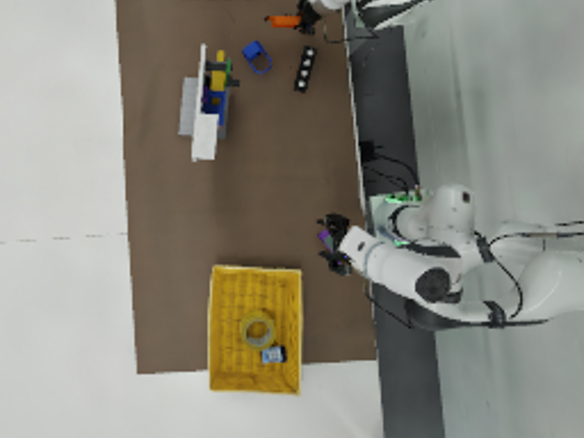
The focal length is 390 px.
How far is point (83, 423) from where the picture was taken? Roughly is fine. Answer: 128 cm
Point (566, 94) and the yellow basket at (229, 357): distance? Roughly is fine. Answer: 134 cm
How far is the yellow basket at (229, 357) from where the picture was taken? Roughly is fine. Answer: 135 cm
